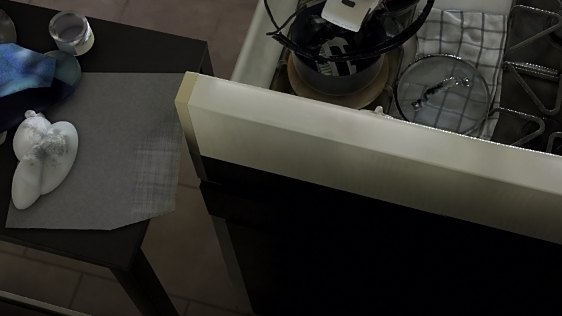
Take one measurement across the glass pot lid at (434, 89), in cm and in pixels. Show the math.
Physical size ≈ 16.8 cm
Edges: (396, 80), (489, 103)
Size in pixels = √((489 - 396)² + (103 - 80)²) = 96 px
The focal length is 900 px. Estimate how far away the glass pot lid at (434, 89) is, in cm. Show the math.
Distance from the camera = focal length × physical size / size in pixels = 900 × 16.8 / 96 = 157.5 cm
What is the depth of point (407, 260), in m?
1.623
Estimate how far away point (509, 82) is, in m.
1.652
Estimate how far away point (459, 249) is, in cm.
152.4
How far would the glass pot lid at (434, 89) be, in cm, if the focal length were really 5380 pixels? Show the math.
Distance from the camera = focal length × physical size / size in pixels = 5380 × 16.8 / 96 = 941.5 cm
